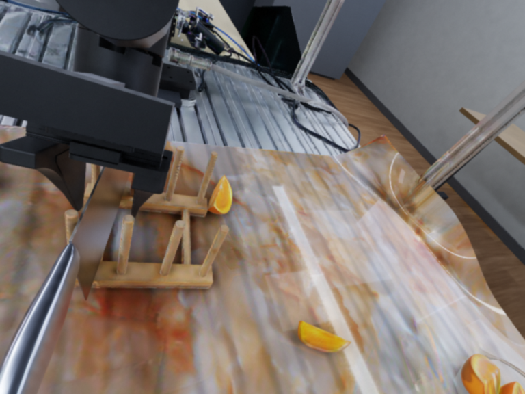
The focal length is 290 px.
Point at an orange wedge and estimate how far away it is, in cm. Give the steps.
Location: (310, 333)
Opposite edges: (298, 330), (342, 349)
Apparent span = √((342 - 298)² + (349 - 330)²) = 48 px
Actual span ≈ 6.0 cm
Depth = focal length · actual span / apparent span = 290 · 6.0 / 48 = 36.2 cm
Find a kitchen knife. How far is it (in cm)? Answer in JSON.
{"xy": [89, 238], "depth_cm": 27.2}
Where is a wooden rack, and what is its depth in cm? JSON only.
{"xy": [122, 278], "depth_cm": 31.2}
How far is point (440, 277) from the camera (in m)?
0.551
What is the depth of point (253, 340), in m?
0.336
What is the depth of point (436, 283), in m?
0.534
